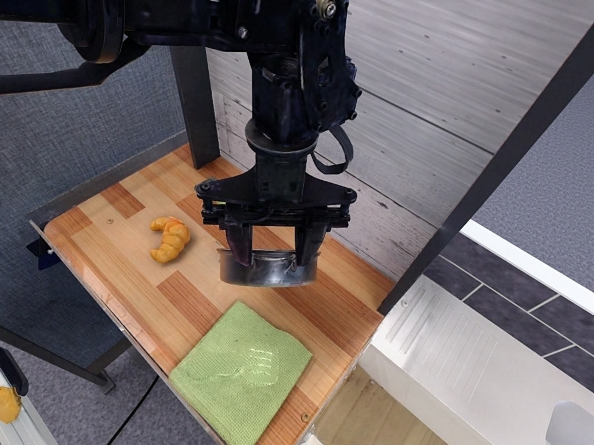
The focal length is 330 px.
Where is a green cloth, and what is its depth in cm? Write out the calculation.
Location: (257, 360)
Edge pixels: (203, 337), (279, 407)
Span in the image = √((279 − 203)² + (407 − 337)²) = 103 px
Physical span ≈ 10.2 cm
Distance = focal length × physical span ÷ span in the image = 330 × 10.2 ÷ 103 = 32.7 cm
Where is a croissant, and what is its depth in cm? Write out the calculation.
Location: (177, 235)
Edge pixels: (169, 216), (170, 260)
Span in the image = √((170 − 169)² + (260 − 216)²) = 44 px
Physical span ≈ 5.6 cm
Distance = focal length × physical span ÷ span in the image = 330 × 5.6 ÷ 44 = 42.0 cm
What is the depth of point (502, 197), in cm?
135.2
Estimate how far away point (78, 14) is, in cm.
8.0
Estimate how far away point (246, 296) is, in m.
0.37
